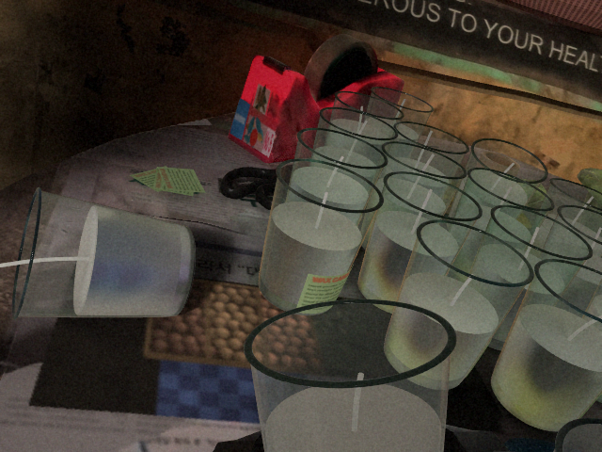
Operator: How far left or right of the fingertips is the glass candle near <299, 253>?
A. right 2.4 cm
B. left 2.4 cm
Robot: B
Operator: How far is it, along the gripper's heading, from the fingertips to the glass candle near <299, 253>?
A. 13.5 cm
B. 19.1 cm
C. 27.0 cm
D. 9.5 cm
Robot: A
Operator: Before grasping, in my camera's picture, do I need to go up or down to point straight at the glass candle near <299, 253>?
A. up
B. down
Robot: A
